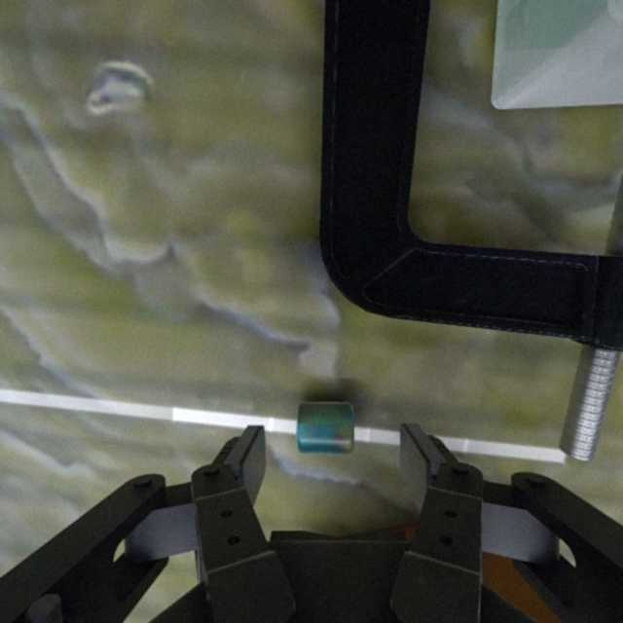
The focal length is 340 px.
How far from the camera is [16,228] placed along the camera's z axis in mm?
172

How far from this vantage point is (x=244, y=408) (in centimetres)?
18.9

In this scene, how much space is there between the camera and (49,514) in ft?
0.679

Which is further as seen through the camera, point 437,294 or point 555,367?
point 555,367

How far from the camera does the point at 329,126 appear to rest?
0.140m

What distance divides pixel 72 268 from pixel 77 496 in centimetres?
13.6

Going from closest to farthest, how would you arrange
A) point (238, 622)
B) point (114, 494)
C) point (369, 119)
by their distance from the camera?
point (238, 622), point (114, 494), point (369, 119)

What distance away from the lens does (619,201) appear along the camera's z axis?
12.8 cm

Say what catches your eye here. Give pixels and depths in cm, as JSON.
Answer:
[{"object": "teal toy block", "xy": [321, 428], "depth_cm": 16.4}]

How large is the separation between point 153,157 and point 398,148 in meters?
0.114

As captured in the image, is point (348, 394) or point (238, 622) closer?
point (238, 622)

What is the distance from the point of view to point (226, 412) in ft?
0.623

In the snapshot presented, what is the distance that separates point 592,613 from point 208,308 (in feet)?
0.550

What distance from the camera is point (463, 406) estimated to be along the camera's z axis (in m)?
0.185

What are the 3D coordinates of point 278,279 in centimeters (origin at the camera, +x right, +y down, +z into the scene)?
(-1.7, -1.6, 17.4)

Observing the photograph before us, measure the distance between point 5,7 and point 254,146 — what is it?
0.407 feet

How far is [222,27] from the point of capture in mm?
152

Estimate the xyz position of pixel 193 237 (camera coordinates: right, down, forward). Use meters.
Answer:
(-0.059, -0.037, 0.171)
